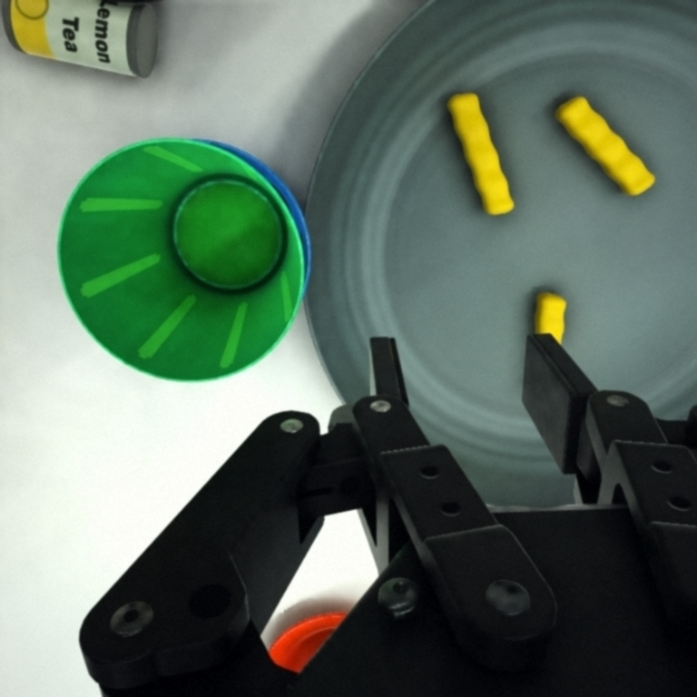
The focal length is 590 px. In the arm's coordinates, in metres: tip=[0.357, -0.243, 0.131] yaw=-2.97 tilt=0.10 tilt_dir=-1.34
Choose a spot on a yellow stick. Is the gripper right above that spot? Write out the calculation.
Yellow stick: at (607, 143)
Going straight down, the gripper lands at: (413, 278)
Gap right in the image ~ 0.081 m
Gap up in the image ~ 0.060 m
Image right, in the arm's axes = (cos(yaw), sin(yaw)) = (cos(-2.97), sin(-2.97)) = (-0.985, -0.171)
Image up, in the arm's axes = (-sin(yaw), cos(yaw)) = (0.171, -0.985)
Move = gap right * image right + gap up * image up = 0.081 * (-0.985, -0.171) + 0.060 * (0.171, -0.985) = (-0.070, -0.073) m
Target = tip + move = (0.357, -0.243) + (-0.070, -0.073) = (0.287, -0.316) m
Length of the move = sqrt((-0.070)**2 + (-0.073)**2) = 0.101 m
Lined up (within 0.02 m)? 0.101 >= 0.02, so no
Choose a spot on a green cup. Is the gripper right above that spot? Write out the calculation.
Green cup: at (155, 240)
Going straight down, the gripper lands at: (413, 278)
Gap right in the image ~ -0.112 m
Gap up in the image ~ 0.026 m
Image right, in the arm's axes = (cos(yaw), sin(yaw)) = (cos(-2.97), sin(-2.97)) = (-0.985, -0.171)
Image up, in the arm's axes = (-sin(yaw), cos(yaw)) = (0.171, -0.985)
Move = gap right * image right + gap up * image up = -0.112 * (-0.985, -0.171) + 0.026 * (0.171, -0.985) = (0.115, -0.006) m
Target = tip + move = (0.357, -0.243) + (0.115, -0.006) = (0.472, -0.249) m
Length of the move = sqrt(0.115**2 + (-0.006)**2) = 0.115 m
Lined up (within 0.02 m)? 0.115 >= 0.02, so no
